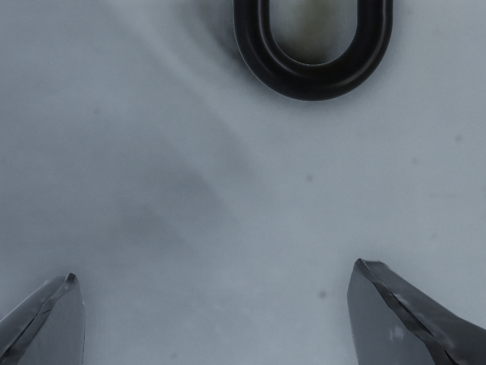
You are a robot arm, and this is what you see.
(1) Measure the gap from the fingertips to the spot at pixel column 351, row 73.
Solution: 0.052 metres.
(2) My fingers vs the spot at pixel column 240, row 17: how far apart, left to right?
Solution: Right by 0.009 metres.
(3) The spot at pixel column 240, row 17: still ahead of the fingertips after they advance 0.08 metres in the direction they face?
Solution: No.
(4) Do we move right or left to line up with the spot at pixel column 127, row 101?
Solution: Left.
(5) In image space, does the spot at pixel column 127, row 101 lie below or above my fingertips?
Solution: Above.
